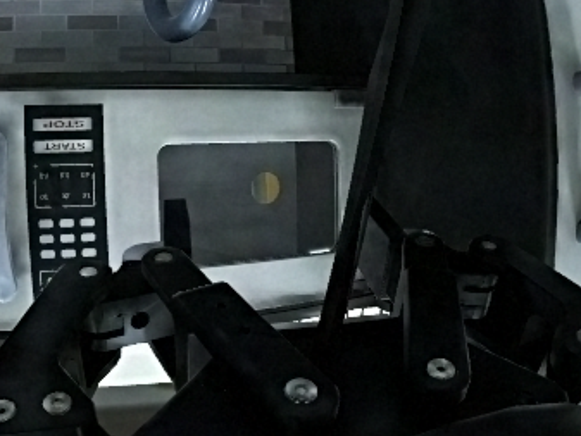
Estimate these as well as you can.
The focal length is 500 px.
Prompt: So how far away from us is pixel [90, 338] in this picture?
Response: The distance between the camera and pixel [90, 338] comes out to 115 mm.

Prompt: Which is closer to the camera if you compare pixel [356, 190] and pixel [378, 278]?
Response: Weighing pixel [356, 190] against pixel [378, 278] for camera distance, the nearer is pixel [356, 190].

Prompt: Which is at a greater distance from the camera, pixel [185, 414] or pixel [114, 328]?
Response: Of pixel [185, 414] and pixel [114, 328], the one sitting further away is pixel [114, 328].

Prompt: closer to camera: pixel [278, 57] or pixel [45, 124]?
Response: Of pixel [278, 57] and pixel [45, 124], the shallower in depth is pixel [45, 124].

